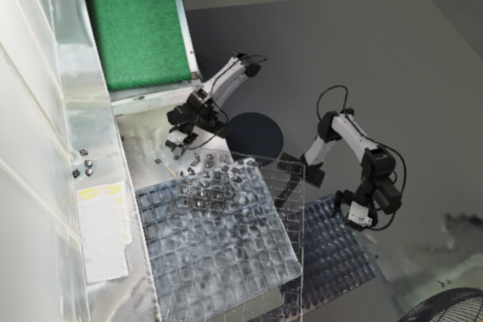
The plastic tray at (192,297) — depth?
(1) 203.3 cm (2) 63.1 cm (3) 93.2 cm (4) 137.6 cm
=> 3
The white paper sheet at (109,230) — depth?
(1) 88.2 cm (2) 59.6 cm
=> 1
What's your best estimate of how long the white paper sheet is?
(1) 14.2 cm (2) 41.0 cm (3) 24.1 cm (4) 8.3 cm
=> 3
